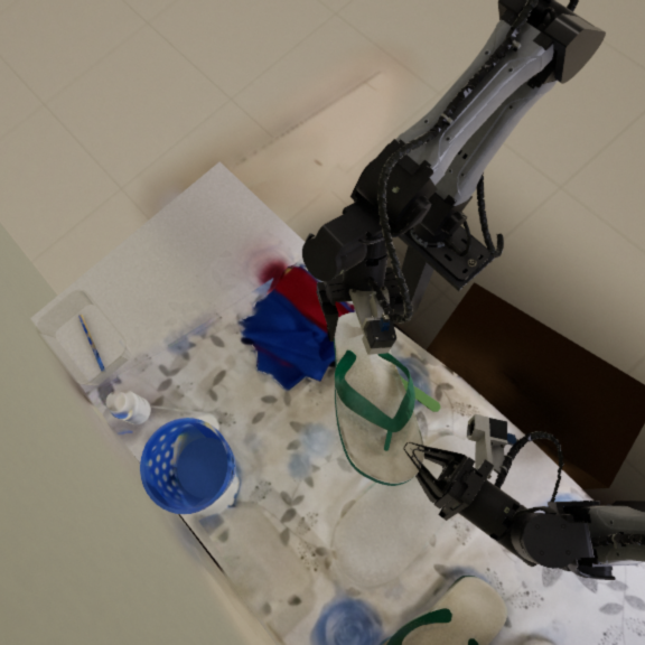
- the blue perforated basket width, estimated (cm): 13.8
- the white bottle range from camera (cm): 87.8
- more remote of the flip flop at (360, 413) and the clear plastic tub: clear plastic tub
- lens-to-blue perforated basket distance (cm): 93.5
